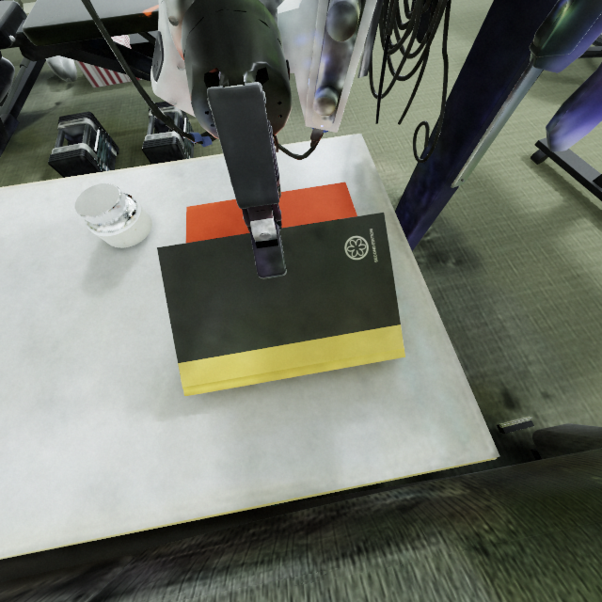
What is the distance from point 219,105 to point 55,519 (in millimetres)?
408

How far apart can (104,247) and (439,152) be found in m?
0.59

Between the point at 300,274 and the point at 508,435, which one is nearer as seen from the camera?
the point at 300,274

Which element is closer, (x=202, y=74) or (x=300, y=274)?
(x=202, y=74)

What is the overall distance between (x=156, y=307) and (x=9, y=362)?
19.5 centimetres

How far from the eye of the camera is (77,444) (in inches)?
10.36

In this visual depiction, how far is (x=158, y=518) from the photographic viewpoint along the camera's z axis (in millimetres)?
235

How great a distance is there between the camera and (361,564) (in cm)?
25.4

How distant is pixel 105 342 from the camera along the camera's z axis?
1.011ft

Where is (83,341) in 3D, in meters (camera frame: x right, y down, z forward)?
(-0.295, 0.055, 0.310)

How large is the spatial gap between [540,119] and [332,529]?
1843 millimetres

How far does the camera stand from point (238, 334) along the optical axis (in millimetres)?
241

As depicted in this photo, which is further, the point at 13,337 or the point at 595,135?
the point at 595,135

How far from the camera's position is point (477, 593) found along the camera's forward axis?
0.23 metres

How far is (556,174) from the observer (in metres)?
0.99

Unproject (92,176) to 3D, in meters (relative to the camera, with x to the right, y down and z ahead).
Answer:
(-0.395, -0.236, 0.433)

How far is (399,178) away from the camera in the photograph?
39.75 inches
